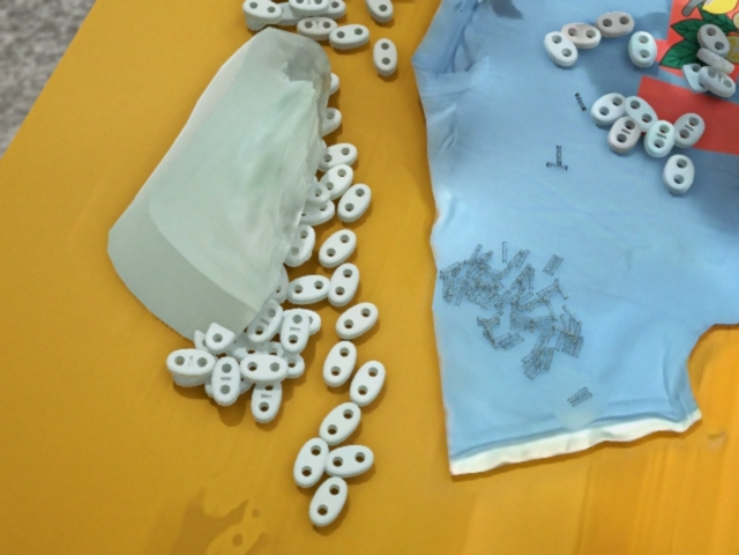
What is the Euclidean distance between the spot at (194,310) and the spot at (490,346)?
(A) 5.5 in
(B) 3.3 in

A

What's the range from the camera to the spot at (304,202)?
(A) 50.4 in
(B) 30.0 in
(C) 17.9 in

C

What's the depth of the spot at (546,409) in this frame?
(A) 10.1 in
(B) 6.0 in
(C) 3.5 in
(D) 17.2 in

D

